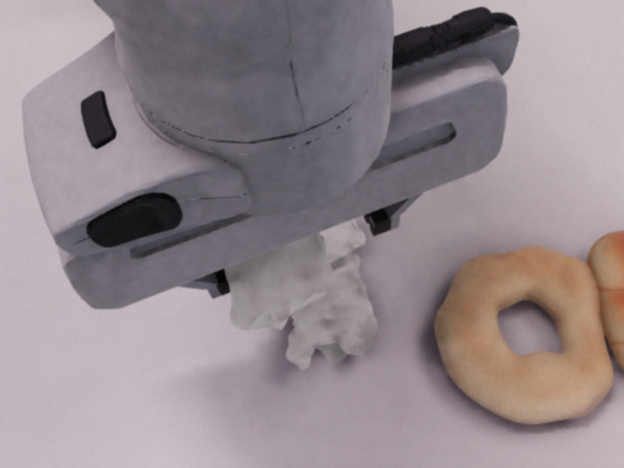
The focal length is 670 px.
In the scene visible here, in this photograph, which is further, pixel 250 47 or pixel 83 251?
pixel 83 251

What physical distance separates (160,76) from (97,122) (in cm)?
4.6

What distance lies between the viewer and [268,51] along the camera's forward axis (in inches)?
6.53

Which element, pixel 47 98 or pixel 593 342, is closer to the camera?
pixel 47 98

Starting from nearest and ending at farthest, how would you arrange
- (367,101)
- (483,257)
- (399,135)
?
(367,101) → (399,135) → (483,257)

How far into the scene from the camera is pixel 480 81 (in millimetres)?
258

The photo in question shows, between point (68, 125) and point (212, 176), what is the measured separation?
0.190ft

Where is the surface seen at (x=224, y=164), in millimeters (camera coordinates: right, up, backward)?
(-27, 21, -204)

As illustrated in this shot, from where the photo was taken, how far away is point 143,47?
0.574ft

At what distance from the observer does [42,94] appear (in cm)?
23.7

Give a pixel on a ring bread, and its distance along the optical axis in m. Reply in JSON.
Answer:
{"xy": [561, 295], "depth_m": 0.392}

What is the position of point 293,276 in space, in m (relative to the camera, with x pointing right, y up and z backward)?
(-0.009, -0.022, -0.345)

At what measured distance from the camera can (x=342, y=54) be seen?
0.183 metres

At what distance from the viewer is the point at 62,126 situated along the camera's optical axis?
227 mm

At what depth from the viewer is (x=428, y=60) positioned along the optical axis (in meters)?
0.256

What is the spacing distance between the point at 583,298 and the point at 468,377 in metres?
0.082

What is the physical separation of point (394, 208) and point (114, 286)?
14.4 cm

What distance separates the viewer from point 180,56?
16.9 centimetres
